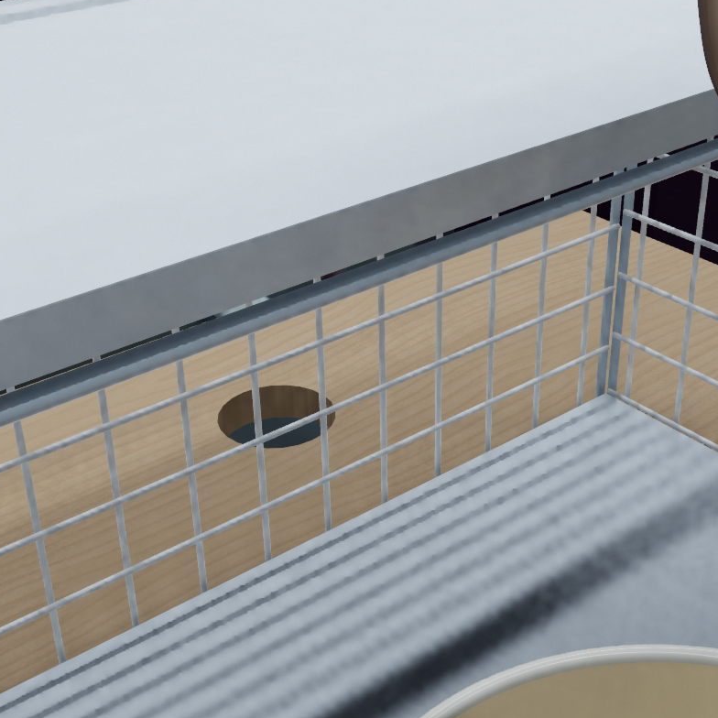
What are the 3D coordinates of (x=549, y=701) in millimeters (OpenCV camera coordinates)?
(23, 41, 152)

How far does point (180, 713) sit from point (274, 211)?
0.22m

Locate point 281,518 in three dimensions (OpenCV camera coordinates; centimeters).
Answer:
(-2.8, 5.7, 45.5)

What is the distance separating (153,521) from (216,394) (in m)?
0.09

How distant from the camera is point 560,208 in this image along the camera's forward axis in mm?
213

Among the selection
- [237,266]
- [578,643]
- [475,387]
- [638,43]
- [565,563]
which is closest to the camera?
[237,266]

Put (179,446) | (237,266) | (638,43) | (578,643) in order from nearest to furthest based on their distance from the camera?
1. (237,266)
2. (638,43)
3. (578,643)
4. (179,446)

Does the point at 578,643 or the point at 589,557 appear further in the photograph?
the point at 589,557

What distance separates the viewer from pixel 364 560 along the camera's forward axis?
0.41m

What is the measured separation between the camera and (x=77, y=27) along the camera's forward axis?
267 millimetres

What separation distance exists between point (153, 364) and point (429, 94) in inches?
3.22

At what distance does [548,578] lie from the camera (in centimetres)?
40.2

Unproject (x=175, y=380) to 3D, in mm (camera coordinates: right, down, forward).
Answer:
(-78, 9, 542)

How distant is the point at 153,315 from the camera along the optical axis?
0.550 feet

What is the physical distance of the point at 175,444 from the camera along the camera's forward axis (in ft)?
1.64

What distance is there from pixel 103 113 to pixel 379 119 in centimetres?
4.8

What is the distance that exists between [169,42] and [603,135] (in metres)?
0.10

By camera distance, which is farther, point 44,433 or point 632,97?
point 44,433

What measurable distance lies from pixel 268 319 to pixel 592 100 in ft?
0.25

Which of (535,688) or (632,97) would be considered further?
(632,97)

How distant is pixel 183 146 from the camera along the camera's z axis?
0.20 metres

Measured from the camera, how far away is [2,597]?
422 millimetres

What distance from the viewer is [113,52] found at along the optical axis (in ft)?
0.82
